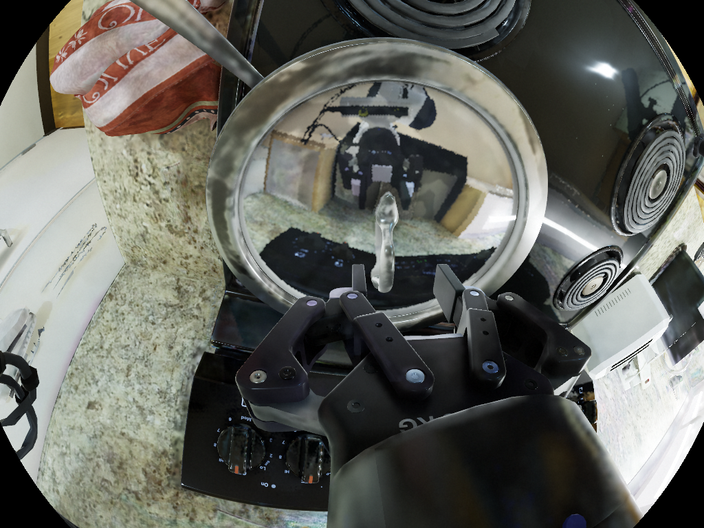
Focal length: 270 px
In this picture, how far from the camera is point (370, 299)?
Answer: 0.285 metres.
Ranking the burner at pixel (487, 27) and point (190, 364) by distance from the camera, which comes out farther?
Answer: Point (190, 364).
Give the depth of point (302, 280) relative to the camera.
Answer: 0.268 metres.
Say the depth of the frying pan at pixel (193, 27).
Answer: 0.092 metres.
Estimate the depth separation of point (534, 69) relative to point (521, 485).
Answer: 0.135 metres.
Estimate how far from the lens point (507, 67) is.
Answer: 0.165 metres.
How far into the scene is point (326, 474), counting from the camera?
Answer: 0.227 metres.
Distance between point (507, 67) and the frying pan at pixel (193, 27) please
Answer: 0.247 metres.
